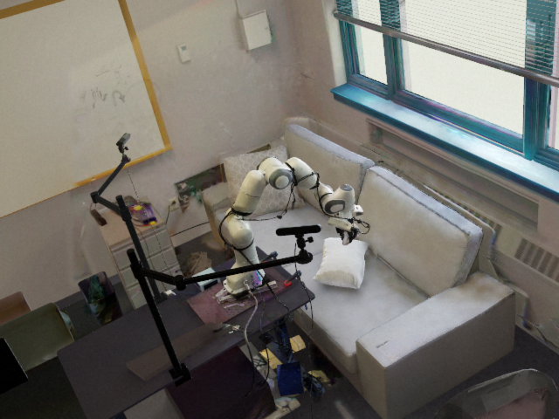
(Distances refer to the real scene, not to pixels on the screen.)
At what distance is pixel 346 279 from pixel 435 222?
0.597 m

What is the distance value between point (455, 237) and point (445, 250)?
91 millimetres

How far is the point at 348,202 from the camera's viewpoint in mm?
3188

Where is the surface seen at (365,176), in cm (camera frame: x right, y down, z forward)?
(54.8, -20.8, 392.8)

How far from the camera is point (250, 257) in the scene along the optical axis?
122.97 inches

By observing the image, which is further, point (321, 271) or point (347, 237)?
point (321, 271)

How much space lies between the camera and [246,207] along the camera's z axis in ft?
9.757

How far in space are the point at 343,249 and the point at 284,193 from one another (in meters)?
0.869

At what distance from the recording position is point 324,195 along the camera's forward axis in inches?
125.97

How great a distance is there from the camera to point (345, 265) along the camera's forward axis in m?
3.564

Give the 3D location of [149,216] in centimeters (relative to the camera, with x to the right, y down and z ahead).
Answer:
(-86.6, 4.4, 412.2)

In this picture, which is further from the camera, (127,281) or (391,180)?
(127,281)

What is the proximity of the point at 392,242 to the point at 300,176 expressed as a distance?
950 millimetres

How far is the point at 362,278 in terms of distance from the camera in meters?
3.605

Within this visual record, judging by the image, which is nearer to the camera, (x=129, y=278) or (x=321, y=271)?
(x=321, y=271)

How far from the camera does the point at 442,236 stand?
334.4 centimetres

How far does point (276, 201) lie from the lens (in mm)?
4400
